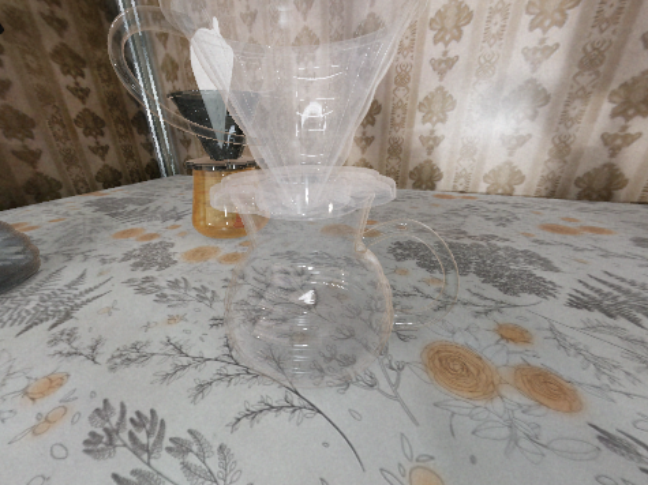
[request] whether the surface at (x=100, y=410) is farther from the viewer than the surface at (x=178, y=51)
A. No B. Yes
[reply] A. No
[request] What is the distance between the camera and the clear glass vessel located at (x=303, y=289)?
A. 12.1 centimeters B. 57.2 centimeters C. 20.3 centimeters D. 34.0 centimeters
[reply] A. 12.1 centimeters
[request] Camera-to-surface at (x=469, y=175) range?
A. 54.0 centimeters B. 24.3 centimeters C. 16.3 centimeters D. 36.3 centimeters
[reply] A. 54.0 centimeters
